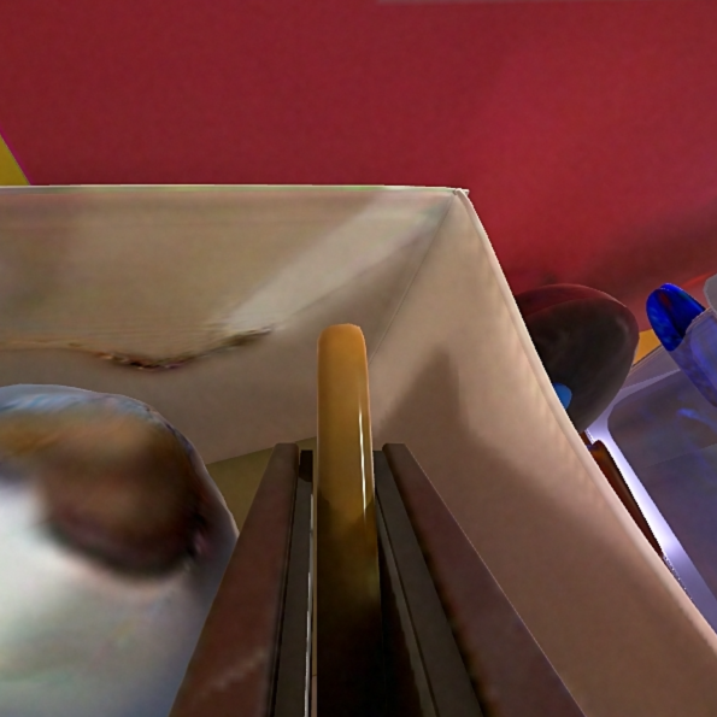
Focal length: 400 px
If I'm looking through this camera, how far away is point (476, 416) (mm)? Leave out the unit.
95
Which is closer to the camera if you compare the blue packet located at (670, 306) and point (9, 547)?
point (9, 547)
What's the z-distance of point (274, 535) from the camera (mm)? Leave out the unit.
43
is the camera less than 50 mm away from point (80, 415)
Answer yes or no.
No.
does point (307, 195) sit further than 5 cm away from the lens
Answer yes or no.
Yes.
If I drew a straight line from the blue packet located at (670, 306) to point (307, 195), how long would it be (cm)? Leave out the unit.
23.5
